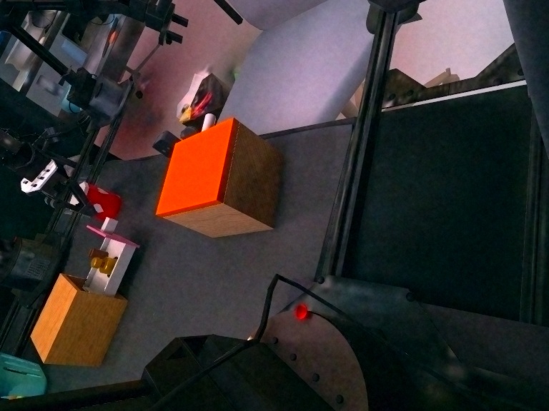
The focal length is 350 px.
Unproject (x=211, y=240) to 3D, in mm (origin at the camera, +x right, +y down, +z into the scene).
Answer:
(-97, 54, 548)

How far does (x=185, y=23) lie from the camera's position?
2.795ft

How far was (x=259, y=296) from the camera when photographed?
442 millimetres

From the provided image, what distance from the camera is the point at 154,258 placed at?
2.094ft

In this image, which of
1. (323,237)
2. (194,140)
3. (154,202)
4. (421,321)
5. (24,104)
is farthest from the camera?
(24,104)

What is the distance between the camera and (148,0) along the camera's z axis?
79.8 cm

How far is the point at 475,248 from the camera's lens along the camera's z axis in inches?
11.96

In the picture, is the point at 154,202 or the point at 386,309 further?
the point at 154,202

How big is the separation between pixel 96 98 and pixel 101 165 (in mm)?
192

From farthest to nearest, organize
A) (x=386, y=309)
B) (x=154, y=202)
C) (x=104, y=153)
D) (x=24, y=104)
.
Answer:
(x=24, y=104), (x=104, y=153), (x=154, y=202), (x=386, y=309)

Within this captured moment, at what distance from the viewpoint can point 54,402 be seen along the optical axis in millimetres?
159

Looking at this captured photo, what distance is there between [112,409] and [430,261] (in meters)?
0.275

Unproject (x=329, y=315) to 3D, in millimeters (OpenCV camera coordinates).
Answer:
(43, 87, 277)

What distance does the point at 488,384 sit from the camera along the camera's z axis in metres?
0.243

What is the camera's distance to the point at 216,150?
17.21 inches

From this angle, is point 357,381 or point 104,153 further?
point 104,153

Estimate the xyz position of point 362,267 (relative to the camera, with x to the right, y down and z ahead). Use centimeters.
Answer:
(9.2, 6.4, 36.6)

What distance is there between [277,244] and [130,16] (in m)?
0.687

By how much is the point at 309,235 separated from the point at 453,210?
0.161 m

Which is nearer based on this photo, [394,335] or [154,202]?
[394,335]

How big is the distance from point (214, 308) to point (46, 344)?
12.44 inches

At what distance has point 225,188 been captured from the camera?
0.412 metres

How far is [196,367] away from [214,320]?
0.897ft
